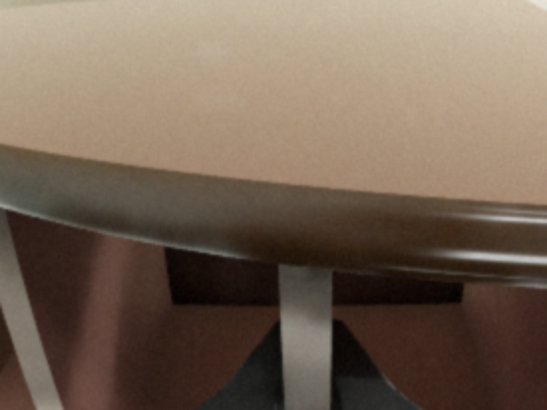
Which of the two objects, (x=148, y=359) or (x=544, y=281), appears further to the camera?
(x=148, y=359)

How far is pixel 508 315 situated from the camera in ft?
0.475

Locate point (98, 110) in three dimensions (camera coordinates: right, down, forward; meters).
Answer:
(-0.022, -0.012, 0.077)

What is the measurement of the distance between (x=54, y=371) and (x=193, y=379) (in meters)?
0.069

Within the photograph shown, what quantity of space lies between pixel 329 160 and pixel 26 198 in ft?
0.108

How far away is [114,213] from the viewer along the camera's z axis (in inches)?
2.41

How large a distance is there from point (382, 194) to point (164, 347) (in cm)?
14.1

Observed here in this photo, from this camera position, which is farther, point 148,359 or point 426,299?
point 426,299

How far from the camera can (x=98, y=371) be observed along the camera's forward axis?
0.128m

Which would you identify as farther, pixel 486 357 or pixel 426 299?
pixel 426 299

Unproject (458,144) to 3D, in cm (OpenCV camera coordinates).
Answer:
(1.9, -0.6, 6.3)

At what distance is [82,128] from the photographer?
71 millimetres

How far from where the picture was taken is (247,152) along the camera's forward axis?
6.3 centimetres

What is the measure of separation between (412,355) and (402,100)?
4.53 inches

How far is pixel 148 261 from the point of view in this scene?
0.172 metres

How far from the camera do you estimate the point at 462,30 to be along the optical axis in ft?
0.372

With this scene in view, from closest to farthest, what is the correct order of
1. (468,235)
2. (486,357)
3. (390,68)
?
(468,235)
(390,68)
(486,357)

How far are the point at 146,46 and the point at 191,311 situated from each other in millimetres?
109

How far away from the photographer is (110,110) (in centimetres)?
7.6

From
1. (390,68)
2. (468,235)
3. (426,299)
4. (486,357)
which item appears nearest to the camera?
(468,235)

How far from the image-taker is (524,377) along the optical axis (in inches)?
5.15

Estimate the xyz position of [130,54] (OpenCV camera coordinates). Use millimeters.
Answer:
(-24, -25, 102)
